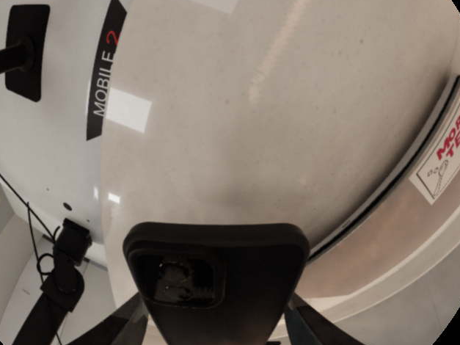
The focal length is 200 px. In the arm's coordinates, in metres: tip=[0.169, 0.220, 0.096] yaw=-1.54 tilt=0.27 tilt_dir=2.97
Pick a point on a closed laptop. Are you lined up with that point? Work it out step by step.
Closed laptop: pixel (433, 194)
Going straight down, the gripper lands at: (221, 215)
Error right in the picture ≈ 0.206 m
Error up in the picture ≈ 0.037 m
Picture right, in the arm's axes = (cos(yaw), sin(yaw)) = (cos(-1.54), sin(-1.54)) = (0.031, -1.000)
Picture up, in the arm's axes = (-sin(yaw), cos(yaw)) = (1.000, 0.031)
Move = error right · picture right + error up · picture up = 0.206 · (0.031, -1.000) + 0.037 · (1.000, 0.031) = (0.043, -0.205) m
New position = tip + move = (0.169, 0.220) + (0.043, -0.205) = (0.212, 0.015) m
Distance to move = √(0.043² + (-0.205)²) = 0.209 m
Lined up (within 0.02 m)? 0.209 ≥ 0.02, so no
